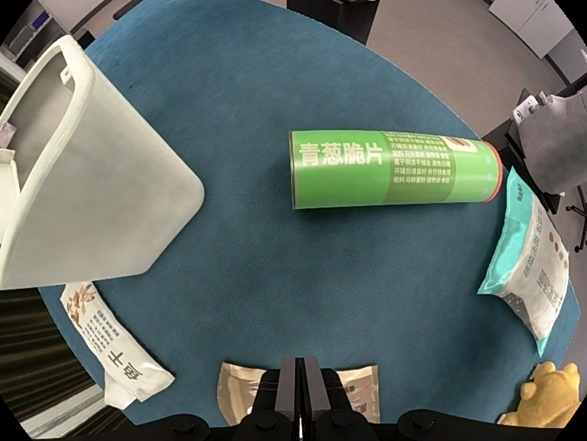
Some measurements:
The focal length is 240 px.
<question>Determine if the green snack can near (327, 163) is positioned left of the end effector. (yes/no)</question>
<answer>no</answer>
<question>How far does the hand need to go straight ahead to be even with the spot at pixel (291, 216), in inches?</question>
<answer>about 5.4 in</answer>
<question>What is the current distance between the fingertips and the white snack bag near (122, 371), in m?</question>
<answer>about 0.244 m</answer>
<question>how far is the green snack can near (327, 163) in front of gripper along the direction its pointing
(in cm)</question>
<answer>about 7.5 cm</answer>
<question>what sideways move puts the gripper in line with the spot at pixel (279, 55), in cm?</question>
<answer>2.1 cm to the left</answer>
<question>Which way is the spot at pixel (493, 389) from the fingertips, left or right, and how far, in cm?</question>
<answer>28.4 cm to the right</answer>
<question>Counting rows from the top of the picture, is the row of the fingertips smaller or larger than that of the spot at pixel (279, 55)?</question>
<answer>larger</answer>
